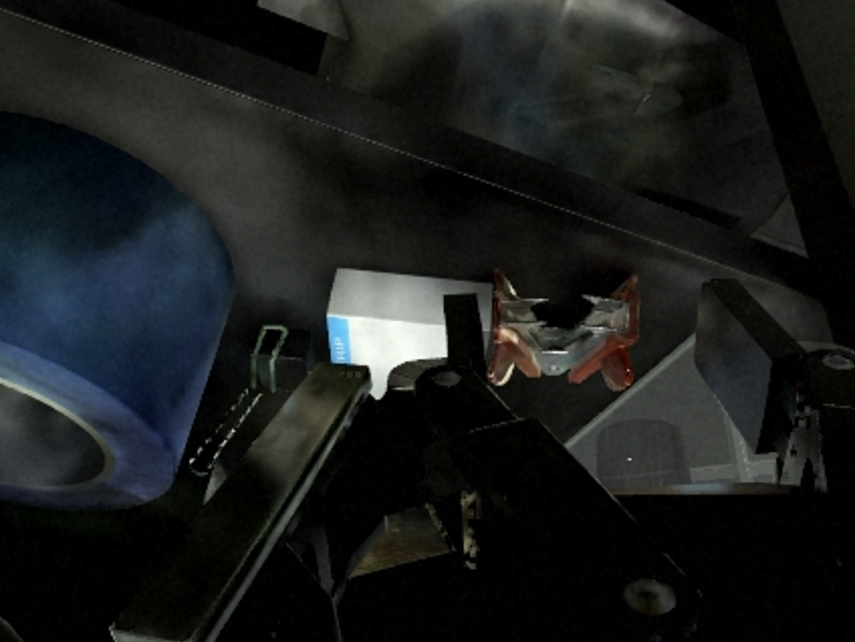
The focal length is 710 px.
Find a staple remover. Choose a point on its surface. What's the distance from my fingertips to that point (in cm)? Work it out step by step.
Where the fingertips would meet: pixel (583, 319), depth ≈ 16.9 cm
Staple remover: pixel (595, 344), depth ≈ 22.4 cm
Ahead = object depth - fingertip depth = 22.4 - 16.9 = 5.5 cm
Right of the fingertips ≈ 1.6 cm
Down from the fingertips ≈ 0.6 cm
Straight-line distance = √(ahead² + right² + down²) = √(5.5² + 1.6² + 0.6²) = 5.8 cm
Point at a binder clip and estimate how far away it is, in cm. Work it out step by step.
Position in the image: (283, 350)
Edge pixels: (250, 357), (314, 357)
Size in the image = 314 - 250 = 64 px
Real size ≈ 2.5 cm
Depth = focal length · real size / size in the image = 710 · 2.5 / 64 = 27.7 cm
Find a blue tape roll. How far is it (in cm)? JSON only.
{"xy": [93, 313], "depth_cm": 18.1}
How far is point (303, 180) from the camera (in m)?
0.212
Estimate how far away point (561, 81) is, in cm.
50.5
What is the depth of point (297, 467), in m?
0.096
